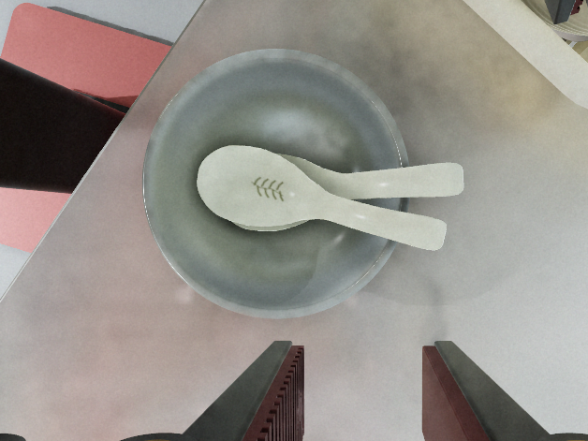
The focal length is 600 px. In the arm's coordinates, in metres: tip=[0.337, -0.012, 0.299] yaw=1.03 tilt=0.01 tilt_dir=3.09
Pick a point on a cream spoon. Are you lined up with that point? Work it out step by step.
Cream spoon: at (225, 191)
Spot straight below the gripper: (362, 284)
Offset right in the image: about -0.097 m
Offset up in the image: about 0.060 m
Image right, in the arm's axes = (cos(yaw), sin(yaw)) = (cos(1.03), sin(1.03)) = (0.515, 0.857)
Image up, in the arm's axes = (-sin(yaw), cos(yaw)) = (-0.857, 0.515)
Move = offset right * image right + offset up * image up = -0.097 * (0.515, 0.857) + 0.060 * (-0.857, 0.515) = (-0.101, -0.052) m
Goal = tip + move = (0.337, -0.012) + (-0.101, -0.052) = (0.236, -0.064) m
Distance to move = sqrt((-0.101)^2 + (-0.052)^2) = 0.114 m
Lined up (within 0.02 m)? 0.114 >= 0.02, so no
